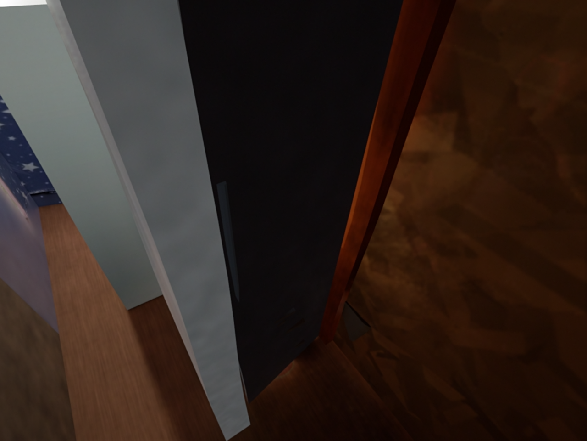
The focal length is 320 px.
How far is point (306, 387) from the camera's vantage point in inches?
63.70

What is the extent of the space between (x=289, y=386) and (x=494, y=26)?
5.309ft

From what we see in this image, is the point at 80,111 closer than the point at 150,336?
Yes

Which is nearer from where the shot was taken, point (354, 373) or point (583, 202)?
point (583, 202)

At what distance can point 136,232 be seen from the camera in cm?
152.9

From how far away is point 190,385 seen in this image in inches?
62.41

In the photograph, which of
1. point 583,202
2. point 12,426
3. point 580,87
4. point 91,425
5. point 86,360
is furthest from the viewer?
point 86,360

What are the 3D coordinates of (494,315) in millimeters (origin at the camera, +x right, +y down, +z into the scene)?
(547, 260, 876)

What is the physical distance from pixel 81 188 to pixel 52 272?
104.1 centimetres

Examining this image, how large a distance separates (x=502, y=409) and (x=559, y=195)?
0.72 meters

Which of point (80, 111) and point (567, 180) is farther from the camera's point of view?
point (80, 111)

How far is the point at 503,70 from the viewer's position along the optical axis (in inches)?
25.06

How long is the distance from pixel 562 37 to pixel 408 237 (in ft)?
2.00

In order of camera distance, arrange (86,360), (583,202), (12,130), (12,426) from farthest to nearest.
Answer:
1. (12,130)
2. (86,360)
3. (12,426)
4. (583,202)

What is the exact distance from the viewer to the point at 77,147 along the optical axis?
1157mm

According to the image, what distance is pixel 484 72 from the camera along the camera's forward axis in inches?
26.23

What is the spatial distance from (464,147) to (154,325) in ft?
5.66

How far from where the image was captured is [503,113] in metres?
0.67

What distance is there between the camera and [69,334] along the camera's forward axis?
1.71m

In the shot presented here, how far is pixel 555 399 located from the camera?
82.3 centimetres

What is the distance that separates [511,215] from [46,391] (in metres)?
1.76

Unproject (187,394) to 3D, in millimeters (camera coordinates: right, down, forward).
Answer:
(-512, 841, 1557)

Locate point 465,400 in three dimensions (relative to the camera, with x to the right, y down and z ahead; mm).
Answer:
(593, 622, 1110)
